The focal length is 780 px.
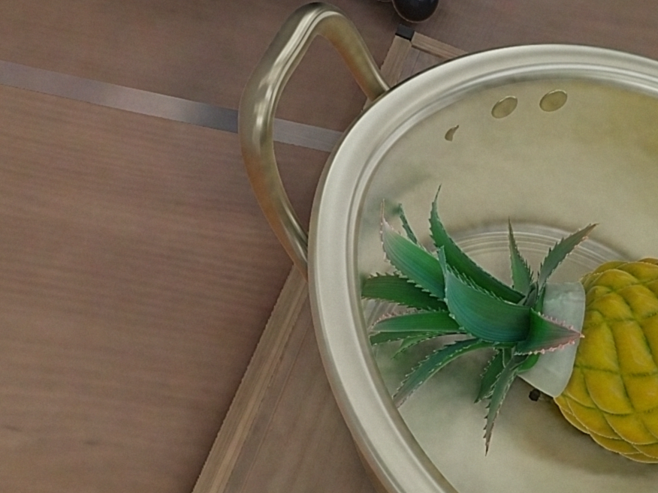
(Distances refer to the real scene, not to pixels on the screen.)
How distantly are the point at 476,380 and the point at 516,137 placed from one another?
7.6cm

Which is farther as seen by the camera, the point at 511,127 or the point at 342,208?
the point at 511,127

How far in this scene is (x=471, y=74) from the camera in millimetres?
213

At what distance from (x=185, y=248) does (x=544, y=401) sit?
13.1 cm

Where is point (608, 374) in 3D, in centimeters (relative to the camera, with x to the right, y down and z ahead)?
(7.3, 3.3, 19.7)

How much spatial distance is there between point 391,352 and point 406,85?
0.082 meters

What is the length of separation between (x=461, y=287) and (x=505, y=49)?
7.0 centimetres

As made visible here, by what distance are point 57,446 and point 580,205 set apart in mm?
183

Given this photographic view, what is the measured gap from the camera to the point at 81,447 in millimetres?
232

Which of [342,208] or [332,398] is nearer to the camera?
[342,208]

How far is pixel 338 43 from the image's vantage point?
7.64 inches

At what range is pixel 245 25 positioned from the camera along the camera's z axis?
338mm

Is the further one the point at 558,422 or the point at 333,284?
the point at 558,422

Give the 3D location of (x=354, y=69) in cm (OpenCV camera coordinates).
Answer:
(0.7, -4.5, 20.2)

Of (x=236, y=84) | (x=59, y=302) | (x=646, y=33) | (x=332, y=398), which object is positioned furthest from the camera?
(x=646, y=33)

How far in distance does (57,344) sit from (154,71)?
12.2cm

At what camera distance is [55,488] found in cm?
22.5

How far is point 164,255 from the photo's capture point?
27.2 centimetres

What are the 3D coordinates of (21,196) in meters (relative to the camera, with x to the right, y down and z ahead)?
(-0.105, -0.017, 0.276)

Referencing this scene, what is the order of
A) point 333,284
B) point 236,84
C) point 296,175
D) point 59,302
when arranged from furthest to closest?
point 236,84 → point 296,175 → point 59,302 → point 333,284

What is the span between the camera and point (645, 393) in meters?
0.192

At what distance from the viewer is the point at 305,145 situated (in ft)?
1.009

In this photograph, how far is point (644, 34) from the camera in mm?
380
